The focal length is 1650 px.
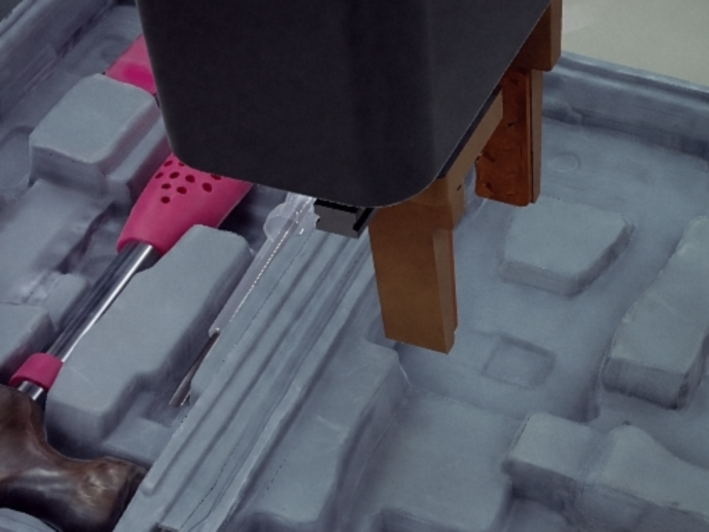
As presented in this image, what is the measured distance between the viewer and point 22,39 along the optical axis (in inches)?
17.18

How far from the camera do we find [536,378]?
1.225 ft

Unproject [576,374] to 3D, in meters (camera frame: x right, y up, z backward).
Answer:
(0.050, -0.025, -0.372)

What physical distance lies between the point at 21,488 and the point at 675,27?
0.25 meters

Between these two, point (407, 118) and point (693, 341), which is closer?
point (407, 118)

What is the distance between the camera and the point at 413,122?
0.770 ft

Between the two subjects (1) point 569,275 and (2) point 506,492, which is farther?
(1) point 569,275

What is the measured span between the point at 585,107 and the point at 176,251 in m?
0.12

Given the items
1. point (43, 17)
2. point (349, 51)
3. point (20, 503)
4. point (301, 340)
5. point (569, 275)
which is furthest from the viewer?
point (43, 17)

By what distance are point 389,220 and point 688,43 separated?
20.2 centimetres

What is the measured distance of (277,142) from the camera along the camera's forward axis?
241 mm

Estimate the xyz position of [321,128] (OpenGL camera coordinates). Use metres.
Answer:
(-0.005, 0.020, -0.235)

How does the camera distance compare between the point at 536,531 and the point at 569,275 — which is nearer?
the point at 536,531

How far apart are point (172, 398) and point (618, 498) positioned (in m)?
0.10

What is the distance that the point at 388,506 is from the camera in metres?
0.34

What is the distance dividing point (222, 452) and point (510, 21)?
4.62 inches

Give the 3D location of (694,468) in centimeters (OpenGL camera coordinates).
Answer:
(6.9, -4.1, -33.3)

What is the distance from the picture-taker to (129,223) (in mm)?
390

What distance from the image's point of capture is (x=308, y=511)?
0.33 metres

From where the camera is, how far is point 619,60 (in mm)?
467

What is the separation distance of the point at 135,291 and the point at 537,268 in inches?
3.75

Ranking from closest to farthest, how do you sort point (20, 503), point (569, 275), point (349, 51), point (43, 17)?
point (349, 51), point (20, 503), point (569, 275), point (43, 17)

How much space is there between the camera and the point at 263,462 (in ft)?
1.09
